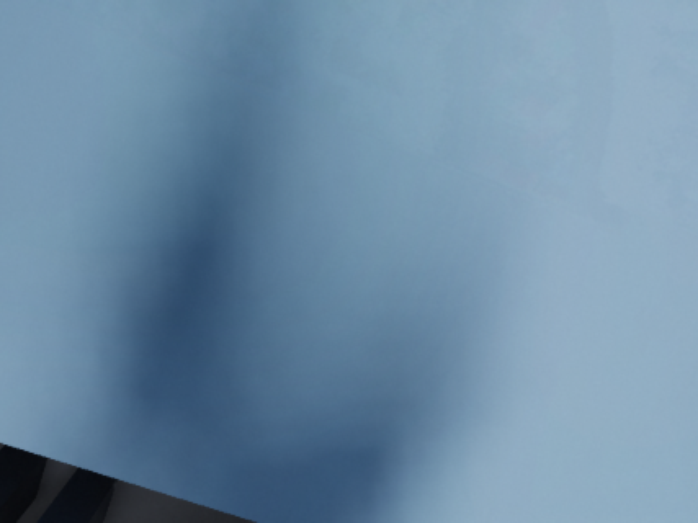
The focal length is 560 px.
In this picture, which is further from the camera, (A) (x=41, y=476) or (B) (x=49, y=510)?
(A) (x=41, y=476)

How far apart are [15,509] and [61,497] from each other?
0.067m

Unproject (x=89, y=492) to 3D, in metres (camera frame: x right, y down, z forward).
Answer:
(-0.326, 0.287, 0.708)

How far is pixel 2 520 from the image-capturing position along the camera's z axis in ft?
2.199

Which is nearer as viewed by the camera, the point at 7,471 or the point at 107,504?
the point at 7,471

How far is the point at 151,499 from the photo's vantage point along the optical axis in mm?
764

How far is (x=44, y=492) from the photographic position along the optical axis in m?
0.764

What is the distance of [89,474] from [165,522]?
0.409 ft

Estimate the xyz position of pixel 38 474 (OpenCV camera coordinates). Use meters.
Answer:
(-0.404, 0.274, 0.737)

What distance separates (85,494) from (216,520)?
173 millimetres

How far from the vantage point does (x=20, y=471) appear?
699 mm

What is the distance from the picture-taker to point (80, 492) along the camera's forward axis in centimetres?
70.3

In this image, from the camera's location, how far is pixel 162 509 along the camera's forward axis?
2.520 feet

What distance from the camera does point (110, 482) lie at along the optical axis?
0.734 meters

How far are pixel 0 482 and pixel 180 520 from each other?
22.6cm

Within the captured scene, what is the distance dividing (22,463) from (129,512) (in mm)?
154

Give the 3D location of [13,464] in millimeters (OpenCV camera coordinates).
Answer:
(-416, 250, 704)

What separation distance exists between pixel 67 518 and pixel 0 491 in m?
0.084

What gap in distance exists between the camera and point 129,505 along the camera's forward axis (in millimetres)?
768

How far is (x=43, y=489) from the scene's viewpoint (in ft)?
2.502
